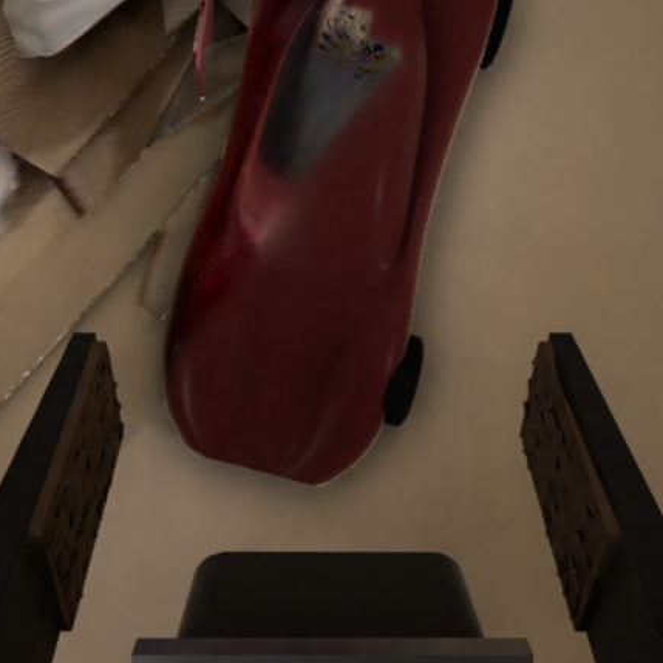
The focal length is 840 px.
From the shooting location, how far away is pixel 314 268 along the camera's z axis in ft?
0.76

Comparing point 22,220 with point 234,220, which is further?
point 22,220

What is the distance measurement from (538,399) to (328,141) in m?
0.10

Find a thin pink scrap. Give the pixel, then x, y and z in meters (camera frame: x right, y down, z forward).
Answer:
[206, 22], at (-0.035, -0.088, 0.236)

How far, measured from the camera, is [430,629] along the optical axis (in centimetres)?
6.2

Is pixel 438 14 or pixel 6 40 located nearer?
pixel 438 14

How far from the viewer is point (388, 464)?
260mm

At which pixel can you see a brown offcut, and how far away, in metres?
(101,173), 0.261 metres

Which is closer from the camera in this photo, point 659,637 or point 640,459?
point 659,637

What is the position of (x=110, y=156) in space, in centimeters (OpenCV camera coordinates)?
(-6.9, -5.5, 26.1)

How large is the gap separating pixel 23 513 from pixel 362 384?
0.13m

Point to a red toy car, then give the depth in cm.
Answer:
(356, 163), 21.8 cm

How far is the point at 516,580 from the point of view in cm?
25.8

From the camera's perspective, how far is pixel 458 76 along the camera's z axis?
9.27 inches

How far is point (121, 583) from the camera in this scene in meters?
0.26

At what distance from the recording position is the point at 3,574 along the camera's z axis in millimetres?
112

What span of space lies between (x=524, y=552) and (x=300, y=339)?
9.7cm

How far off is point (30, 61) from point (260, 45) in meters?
0.08

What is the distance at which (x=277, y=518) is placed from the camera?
259 mm

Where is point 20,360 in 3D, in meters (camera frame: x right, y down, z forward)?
(-0.096, 0.009, 0.259)
